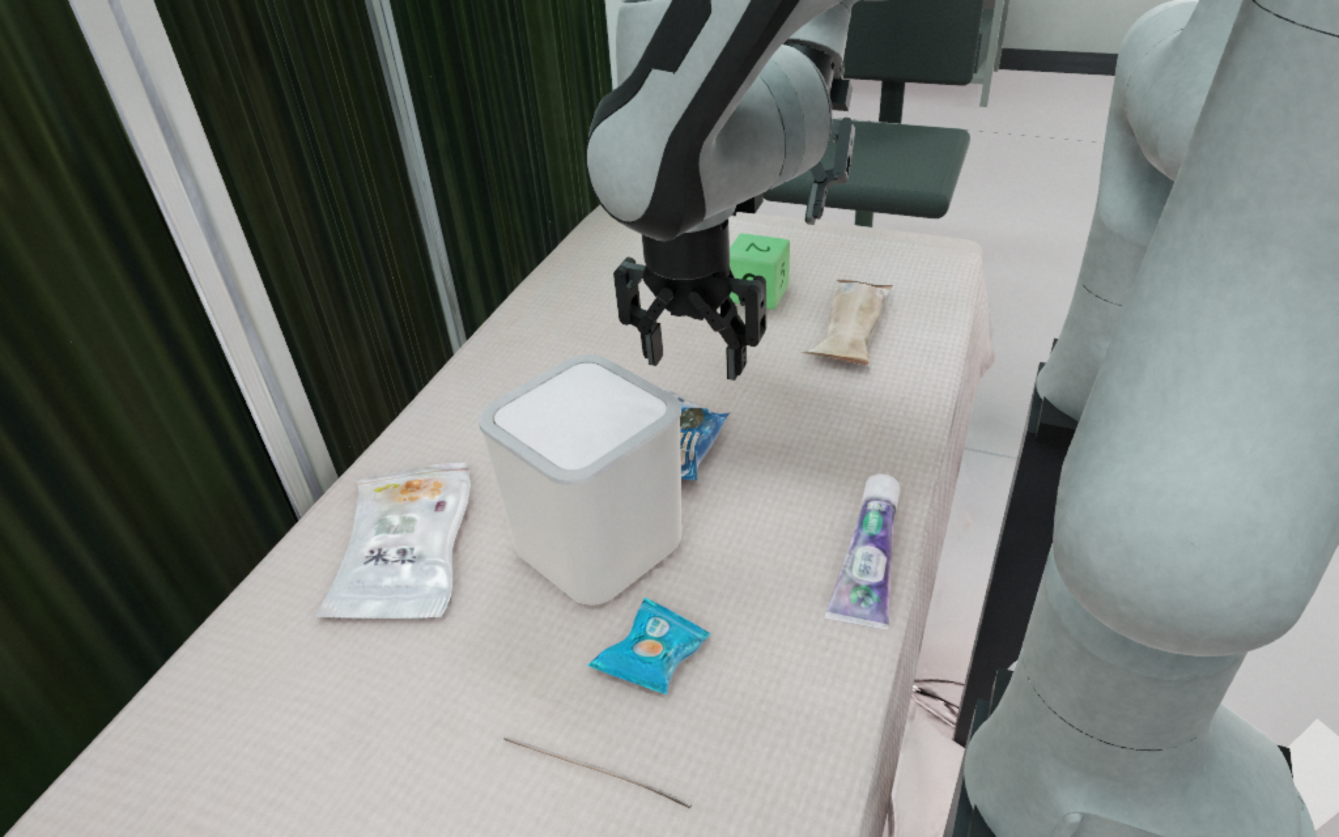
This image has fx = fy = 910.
> Would the white trash bin near (555, 437) make it through a 9 cm-wide passage? Yes or no?
no
> closer one? the brown snack packet near (855, 314) / the white trash bin near (555, 437)
Tell me briefly.
The white trash bin, by the look of it.
> How far off is the bright blue snack packet near (658, 642) from whoever took this picture? Tell me briefly.
Estimated at 76.1 cm.
